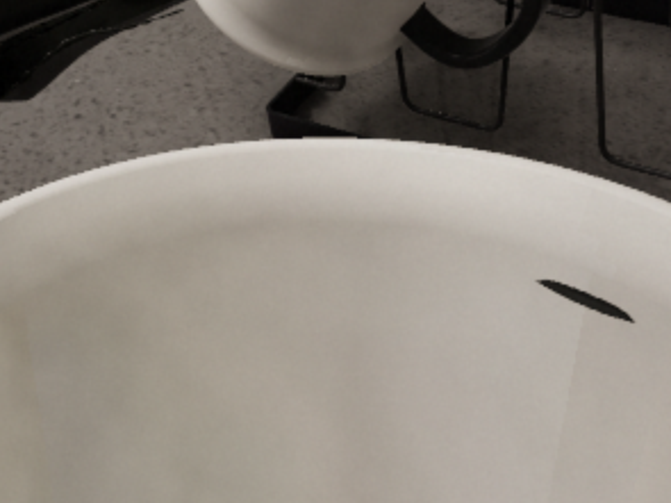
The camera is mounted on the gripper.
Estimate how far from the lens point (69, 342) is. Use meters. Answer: 0.126 m
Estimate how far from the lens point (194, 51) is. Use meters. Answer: 0.512 m
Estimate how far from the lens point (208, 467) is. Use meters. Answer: 0.149 m
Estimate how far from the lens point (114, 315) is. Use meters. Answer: 0.129 m
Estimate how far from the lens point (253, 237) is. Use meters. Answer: 0.134 m
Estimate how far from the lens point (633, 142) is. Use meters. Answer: 0.427 m
